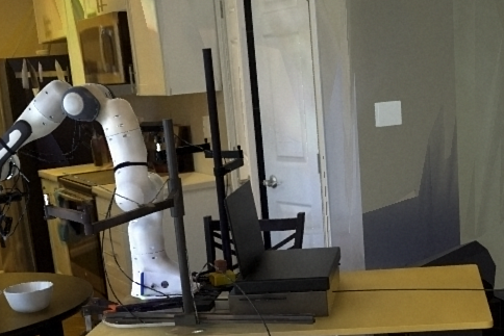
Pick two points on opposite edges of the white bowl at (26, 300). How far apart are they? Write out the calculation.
Real size ≈ 14.4 cm
Edges: (6, 297), (52, 297)
Size in pixels = 52 - 6 = 46 px
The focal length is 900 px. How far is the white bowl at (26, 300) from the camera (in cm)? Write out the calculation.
Distance = focal length · real size / size in pixels = 900 · 14.4 / 46 = 281.7 cm
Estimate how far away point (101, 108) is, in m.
2.78
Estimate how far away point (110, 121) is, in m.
2.78
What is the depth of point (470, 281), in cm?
293.1
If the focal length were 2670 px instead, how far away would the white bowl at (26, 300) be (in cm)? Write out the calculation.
Distance = focal length · real size / size in pixels = 2670 · 14.4 / 46 = 835.8 cm
